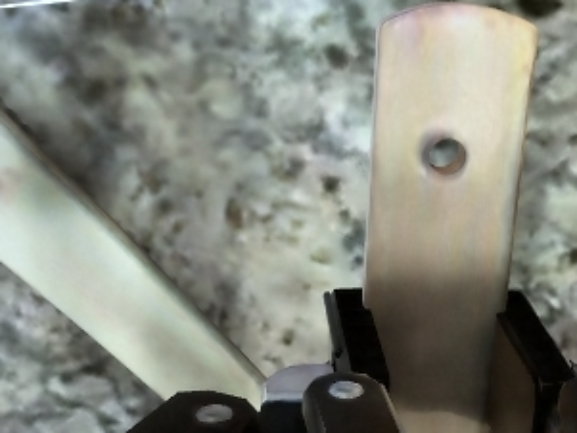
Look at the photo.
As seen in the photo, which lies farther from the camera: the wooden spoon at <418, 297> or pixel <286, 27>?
Pixel <286, 27>
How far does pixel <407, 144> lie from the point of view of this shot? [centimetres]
Around 15 cm
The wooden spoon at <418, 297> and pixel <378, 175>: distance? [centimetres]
Around 2 cm
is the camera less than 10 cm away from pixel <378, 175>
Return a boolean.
False
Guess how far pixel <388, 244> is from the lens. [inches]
Around 6 in
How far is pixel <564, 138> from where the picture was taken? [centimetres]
Around 23 cm
